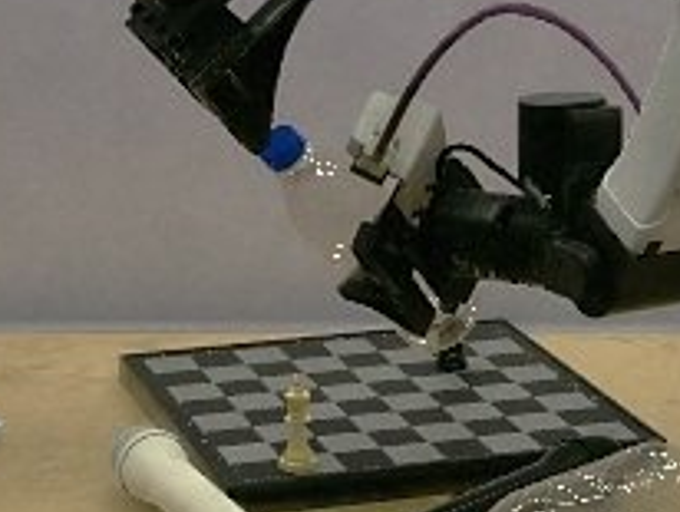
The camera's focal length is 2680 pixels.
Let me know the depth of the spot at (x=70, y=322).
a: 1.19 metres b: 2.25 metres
b
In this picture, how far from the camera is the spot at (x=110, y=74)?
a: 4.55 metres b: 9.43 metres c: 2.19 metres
c
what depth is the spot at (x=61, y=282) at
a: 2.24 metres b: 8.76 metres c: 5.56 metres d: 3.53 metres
a
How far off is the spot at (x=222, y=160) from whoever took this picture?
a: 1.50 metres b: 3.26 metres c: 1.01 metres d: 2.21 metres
d
